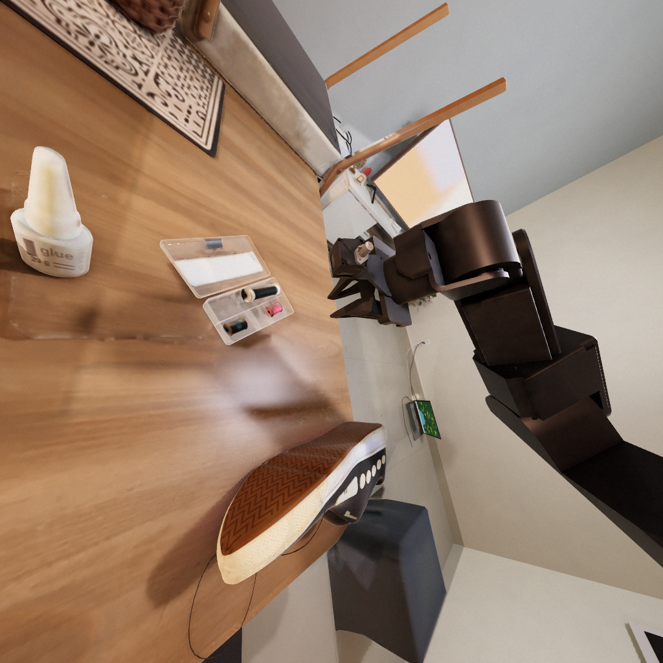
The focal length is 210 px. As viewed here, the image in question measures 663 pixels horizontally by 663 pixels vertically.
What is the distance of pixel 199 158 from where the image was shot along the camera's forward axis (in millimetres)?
335

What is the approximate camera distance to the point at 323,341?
421 mm

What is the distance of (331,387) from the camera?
39.6cm

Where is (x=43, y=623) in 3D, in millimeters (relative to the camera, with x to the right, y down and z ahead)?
(-180, 182, 130)

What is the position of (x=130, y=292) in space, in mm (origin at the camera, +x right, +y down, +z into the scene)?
(-207, -40, 214)

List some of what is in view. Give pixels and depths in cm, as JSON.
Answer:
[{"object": "upturned chair", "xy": [242, 59], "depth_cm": 42.4}, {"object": "white glue bottle", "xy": [32, 241], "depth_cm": 14.6}, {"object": "patterned placemat", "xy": [144, 56], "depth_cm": 31.4}, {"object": "large black thread spool", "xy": [270, 289], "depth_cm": 33.0}, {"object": "clear plastic sewing box", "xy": [228, 266], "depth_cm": 30.0}]

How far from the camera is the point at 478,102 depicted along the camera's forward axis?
520mm

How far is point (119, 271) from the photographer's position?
8.38 inches

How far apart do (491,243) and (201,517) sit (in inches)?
14.10

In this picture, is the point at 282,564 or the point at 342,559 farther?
the point at 342,559

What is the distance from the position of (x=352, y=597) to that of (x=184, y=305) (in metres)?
1.533

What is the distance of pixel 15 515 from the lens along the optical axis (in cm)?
13.4

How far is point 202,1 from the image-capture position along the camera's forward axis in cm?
35.1

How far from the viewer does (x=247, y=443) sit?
0.828ft

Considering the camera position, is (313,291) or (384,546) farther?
(384,546)

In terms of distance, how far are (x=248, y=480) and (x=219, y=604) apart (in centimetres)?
9.6

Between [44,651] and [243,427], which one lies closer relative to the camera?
[44,651]

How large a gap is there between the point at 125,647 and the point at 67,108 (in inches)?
19.33
